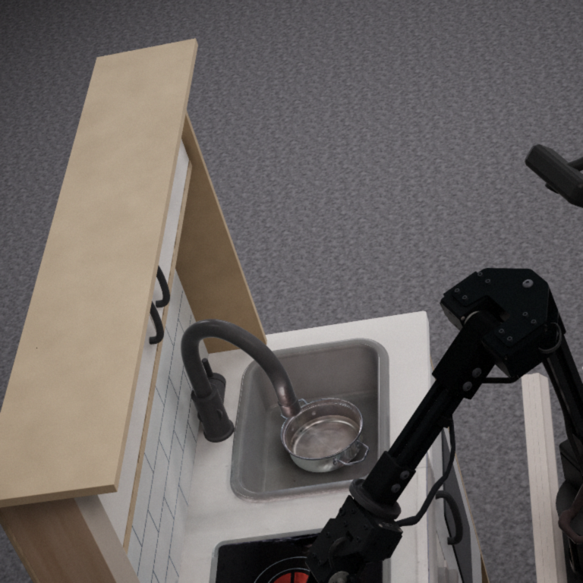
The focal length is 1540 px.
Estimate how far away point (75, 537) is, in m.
1.23
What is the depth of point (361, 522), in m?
1.30
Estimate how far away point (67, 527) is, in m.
1.22
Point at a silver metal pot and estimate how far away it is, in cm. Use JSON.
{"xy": [340, 423], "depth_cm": 186.2}
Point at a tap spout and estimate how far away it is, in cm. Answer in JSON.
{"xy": [200, 330], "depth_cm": 167.4}
